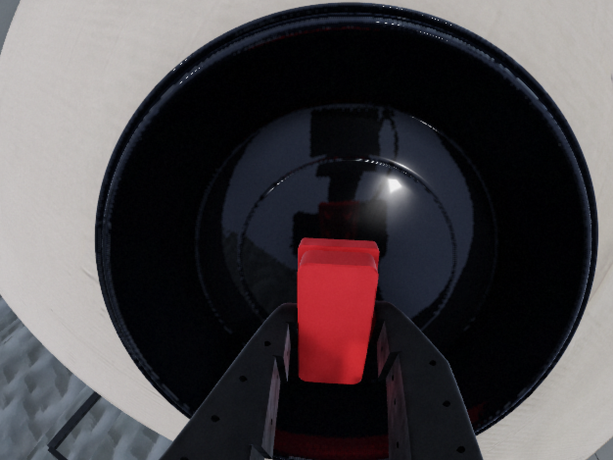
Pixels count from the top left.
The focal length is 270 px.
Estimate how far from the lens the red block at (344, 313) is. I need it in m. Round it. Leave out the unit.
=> 0.06
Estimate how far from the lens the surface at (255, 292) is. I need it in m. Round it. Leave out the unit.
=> 0.10
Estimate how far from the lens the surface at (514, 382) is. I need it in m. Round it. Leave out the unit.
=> 0.06
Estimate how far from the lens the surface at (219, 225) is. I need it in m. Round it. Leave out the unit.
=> 0.10
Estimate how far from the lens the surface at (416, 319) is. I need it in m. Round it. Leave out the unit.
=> 0.10
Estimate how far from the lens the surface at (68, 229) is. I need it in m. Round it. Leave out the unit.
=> 0.11
